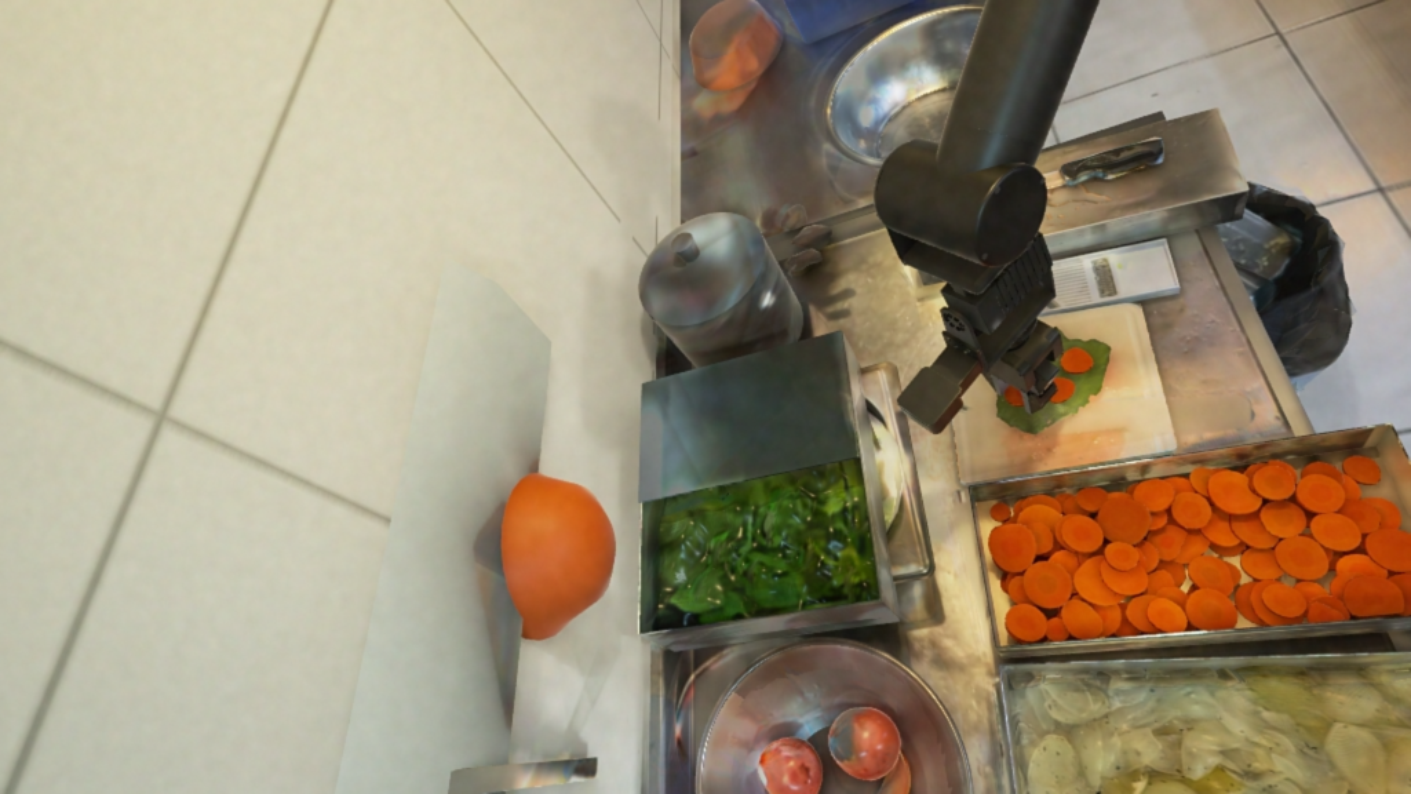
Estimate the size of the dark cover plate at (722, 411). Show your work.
Real size ≈ 24.6 cm
Edges: (639, 437), (849, 394)
Size in the image = sqrt((849 - 639)^2 + (437 - 394)^2) = 214 px
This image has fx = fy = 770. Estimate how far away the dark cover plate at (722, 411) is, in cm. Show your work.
Depth = focal length * real size / size in the image = 770 * 24.6 / 214 = 88.5 cm
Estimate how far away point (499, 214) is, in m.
0.795
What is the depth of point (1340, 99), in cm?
177.4
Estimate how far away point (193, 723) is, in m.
0.406
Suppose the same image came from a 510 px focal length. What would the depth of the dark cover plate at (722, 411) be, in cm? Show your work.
Depth = focal length * real size / size in the image = 510 * 24.6 / 214 = 58.6 cm
